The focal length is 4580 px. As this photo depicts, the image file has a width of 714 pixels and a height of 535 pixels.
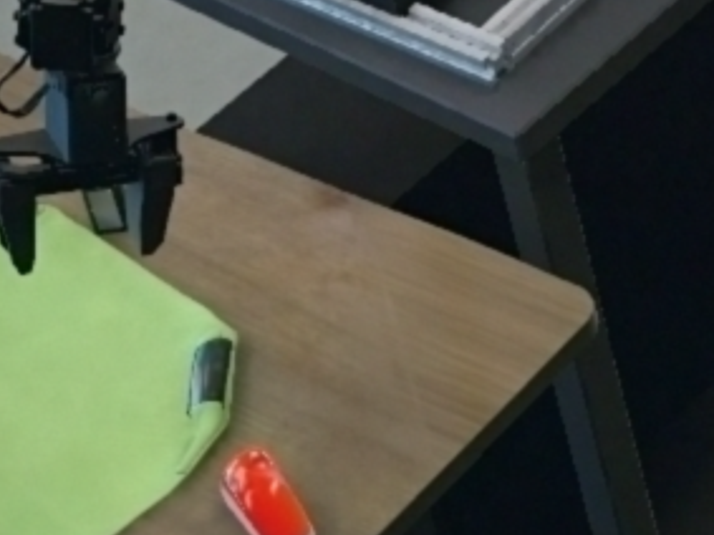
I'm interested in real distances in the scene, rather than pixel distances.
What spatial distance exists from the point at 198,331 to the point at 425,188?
45.7 cm

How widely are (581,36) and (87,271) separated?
301 mm

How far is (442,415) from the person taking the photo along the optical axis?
2271 mm

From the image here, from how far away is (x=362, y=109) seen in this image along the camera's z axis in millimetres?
2844

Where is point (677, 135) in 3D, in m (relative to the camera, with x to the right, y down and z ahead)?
(0.206, -0.085, 2.945)

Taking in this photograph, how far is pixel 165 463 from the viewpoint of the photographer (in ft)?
7.497

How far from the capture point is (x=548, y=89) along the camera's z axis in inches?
96.62

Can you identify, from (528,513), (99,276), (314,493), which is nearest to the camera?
(314,493)

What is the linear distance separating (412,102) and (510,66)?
60 millimetres

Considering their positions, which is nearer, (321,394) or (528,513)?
(321,394)

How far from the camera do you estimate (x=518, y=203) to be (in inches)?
98.32

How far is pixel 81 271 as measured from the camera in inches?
94.85

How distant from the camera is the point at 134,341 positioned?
2.359m

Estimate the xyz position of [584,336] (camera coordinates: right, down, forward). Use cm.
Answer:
(11.4, 3.5, 230.1)

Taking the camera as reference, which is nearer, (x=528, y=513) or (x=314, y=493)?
(x=314, y=493)

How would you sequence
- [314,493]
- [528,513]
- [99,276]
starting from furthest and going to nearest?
[528,513] > [99,276] > [314,493]

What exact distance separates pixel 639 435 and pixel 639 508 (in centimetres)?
38.0

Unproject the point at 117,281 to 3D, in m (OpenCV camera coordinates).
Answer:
(-0.125, 0.007, 2.397)

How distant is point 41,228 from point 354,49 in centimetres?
20.7

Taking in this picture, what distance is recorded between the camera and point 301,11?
2551 millimetres

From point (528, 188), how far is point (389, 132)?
353mm

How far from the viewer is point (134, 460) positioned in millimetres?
2292
